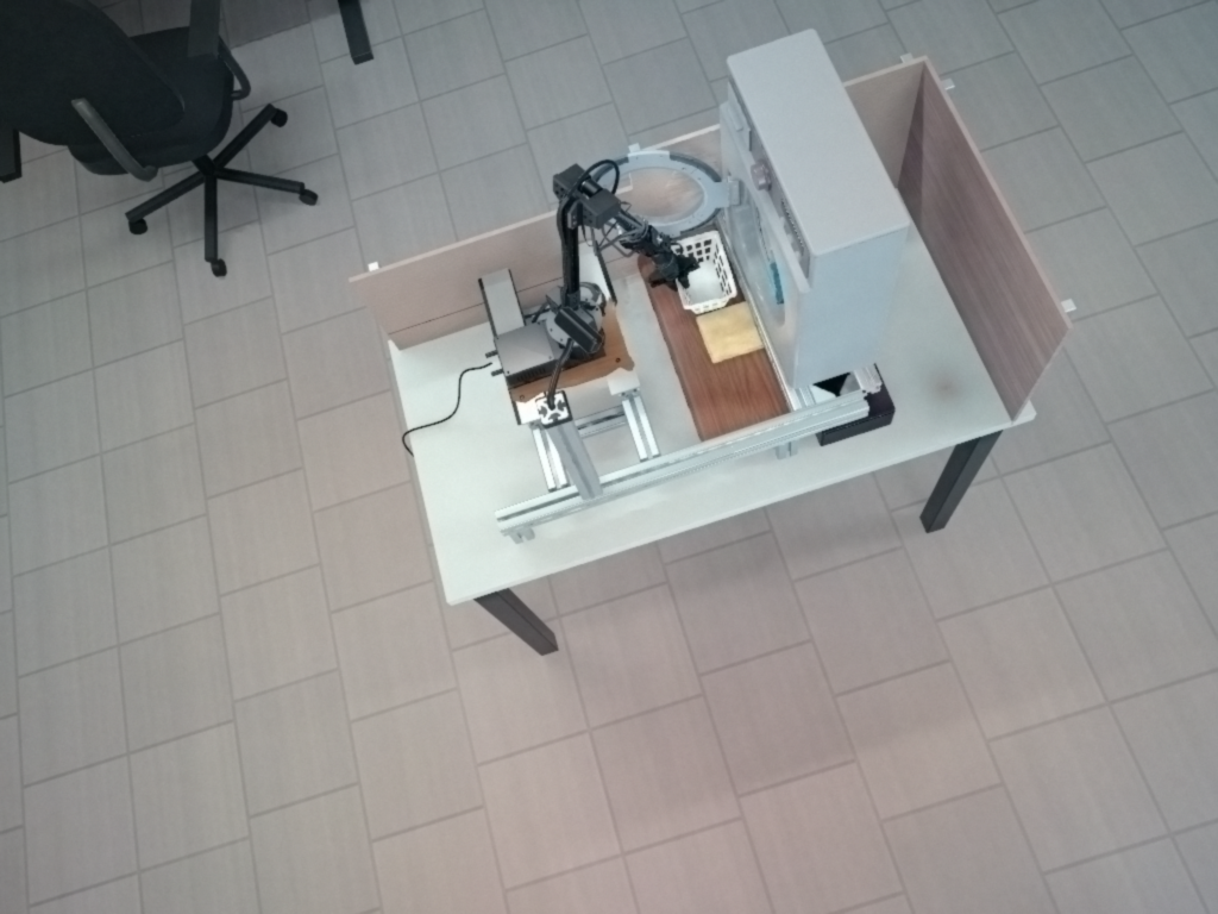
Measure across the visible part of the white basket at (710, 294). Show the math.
Real size ≈ 14.5 cm
Edge pixels: (692, 237), (712, 309)
Size in the image = √((712 - 692)² + (309 - 237)²) = 75 px
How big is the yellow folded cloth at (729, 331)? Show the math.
Real size ≈ 10.2 cm
Edge pixels: (704, 340), (755, 323)
Size in the image = √((755 - 704)² + (340 - 323)²) = 54 px
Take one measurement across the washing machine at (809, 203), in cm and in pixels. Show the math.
Real size ≈ 57.1 cm
Edge pixels: (747, 50), (874, 362)
Size in the image = √((874 - 747)² + (362 - 50)²) = 337 px
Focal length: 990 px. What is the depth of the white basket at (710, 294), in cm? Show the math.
Distance = focal length · real size / size in the image = 990 · 14.5 / 75 = 191.4 cm
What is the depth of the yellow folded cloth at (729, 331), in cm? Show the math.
Distance = focal length · real size / size in the image = 990 · 10.2 / 54 = 187.0 cm
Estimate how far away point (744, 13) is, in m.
3.269
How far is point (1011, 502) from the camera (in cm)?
257.4
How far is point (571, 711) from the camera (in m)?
2.543
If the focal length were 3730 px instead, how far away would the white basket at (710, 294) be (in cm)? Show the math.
Distance = focal length · real size / size in the image = 3730 · 14.5 / 75 = 721.1 cm
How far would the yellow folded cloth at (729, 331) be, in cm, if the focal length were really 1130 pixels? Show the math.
Distance = focal length · real size / size in the image = 1130 · 10.2 / 54 = 213.4 cm
